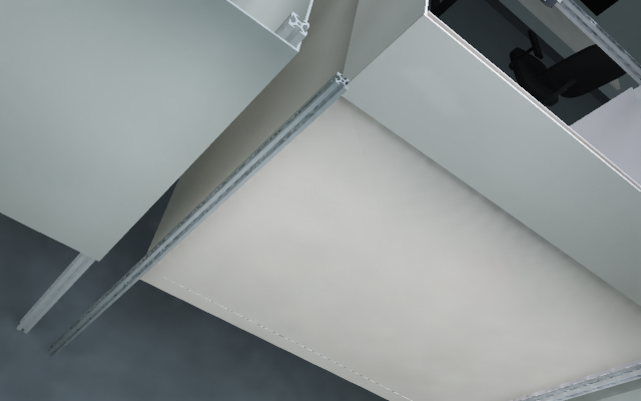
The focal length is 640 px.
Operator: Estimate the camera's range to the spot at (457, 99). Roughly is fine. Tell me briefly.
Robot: About 121 centimeters from the camera.
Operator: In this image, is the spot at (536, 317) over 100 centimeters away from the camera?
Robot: yes
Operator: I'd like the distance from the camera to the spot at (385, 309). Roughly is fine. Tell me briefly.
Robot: About 182 centimeters.
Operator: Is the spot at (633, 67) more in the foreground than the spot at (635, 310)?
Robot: no
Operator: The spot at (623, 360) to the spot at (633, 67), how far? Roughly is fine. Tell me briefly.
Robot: roughly 105 centimeters
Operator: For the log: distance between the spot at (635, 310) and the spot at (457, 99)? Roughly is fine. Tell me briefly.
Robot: ~85 centimeters
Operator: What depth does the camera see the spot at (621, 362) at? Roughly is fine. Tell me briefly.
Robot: It's about 185 centimeters away.
